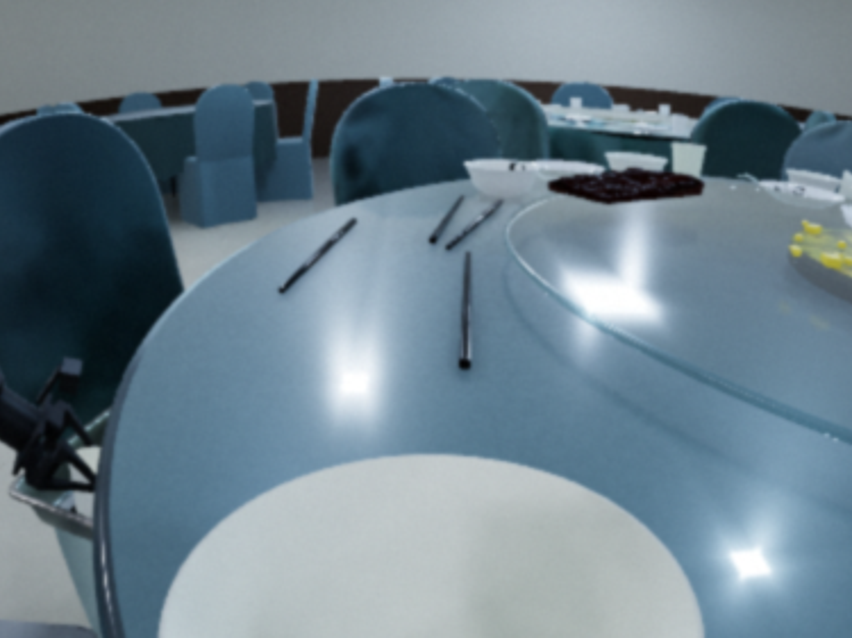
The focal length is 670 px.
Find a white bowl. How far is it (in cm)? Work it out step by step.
Position in the image: (514, 173)
Endpoints: (470, 178), (533, 178)
Size in pixels = 533 - 470 = 63 px
Actual size ≈ 9.3 cm
Depth = focal length · actual size / size in pixels = 670 · 9.3 / 63 = 98.9 cm
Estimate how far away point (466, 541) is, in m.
0.11
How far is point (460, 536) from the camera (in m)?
0.11
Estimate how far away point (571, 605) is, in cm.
10.3
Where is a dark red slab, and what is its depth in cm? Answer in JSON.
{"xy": [689, 185], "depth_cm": 88.3}
